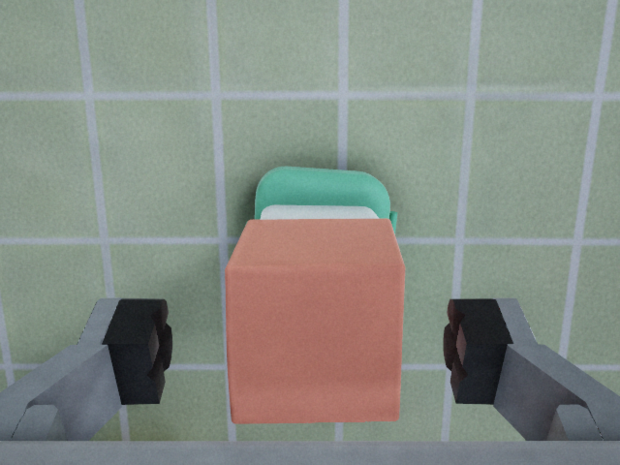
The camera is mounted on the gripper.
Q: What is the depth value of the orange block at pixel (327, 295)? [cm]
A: 11.9 centimeters
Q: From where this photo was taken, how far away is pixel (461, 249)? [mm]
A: 206 millimeters
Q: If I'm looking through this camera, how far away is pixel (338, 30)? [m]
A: 0.185 meters
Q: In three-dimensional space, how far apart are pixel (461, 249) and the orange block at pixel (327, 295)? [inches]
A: 3.9 inches
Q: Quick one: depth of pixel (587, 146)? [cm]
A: 19.5 centimeters
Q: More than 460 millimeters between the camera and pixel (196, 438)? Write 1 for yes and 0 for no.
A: 0
